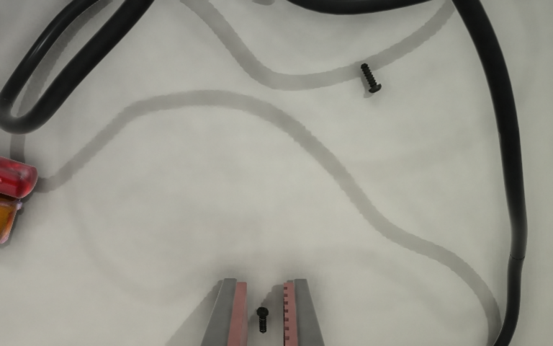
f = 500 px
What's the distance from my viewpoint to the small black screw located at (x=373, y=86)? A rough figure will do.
5 inches
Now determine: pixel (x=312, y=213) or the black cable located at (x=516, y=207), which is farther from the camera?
Pixel (x=312, y=213)
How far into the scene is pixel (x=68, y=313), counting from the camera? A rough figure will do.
6 inches
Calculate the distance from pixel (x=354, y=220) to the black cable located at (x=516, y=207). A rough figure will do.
2 inches
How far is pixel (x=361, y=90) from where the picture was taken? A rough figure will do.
6 inches
